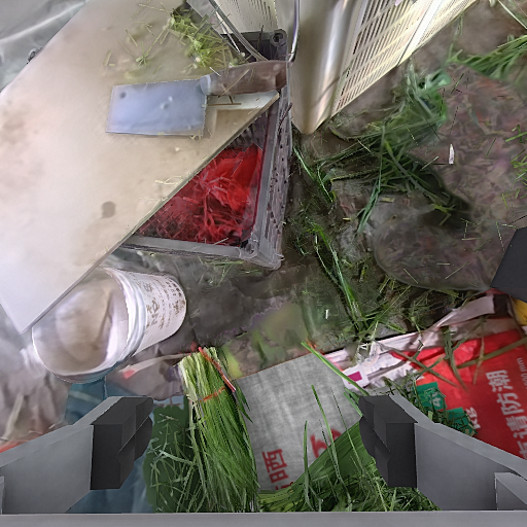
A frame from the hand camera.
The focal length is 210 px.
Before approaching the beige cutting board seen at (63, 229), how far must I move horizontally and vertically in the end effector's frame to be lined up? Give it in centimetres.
left by 31.1, then up by 12.8
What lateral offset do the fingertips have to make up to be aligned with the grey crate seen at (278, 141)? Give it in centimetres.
right by 3.0
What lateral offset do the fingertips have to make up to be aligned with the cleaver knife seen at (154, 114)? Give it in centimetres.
left by 15.7
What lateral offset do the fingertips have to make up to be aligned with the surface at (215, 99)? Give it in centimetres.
left by 6.5
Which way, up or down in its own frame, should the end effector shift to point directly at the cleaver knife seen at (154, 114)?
up
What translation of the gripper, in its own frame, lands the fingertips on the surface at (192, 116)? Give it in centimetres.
left by 9.7, then up by 28.1, then forward by 19.7
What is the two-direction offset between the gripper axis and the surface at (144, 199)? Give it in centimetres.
left by 17.0, then up by 16.6
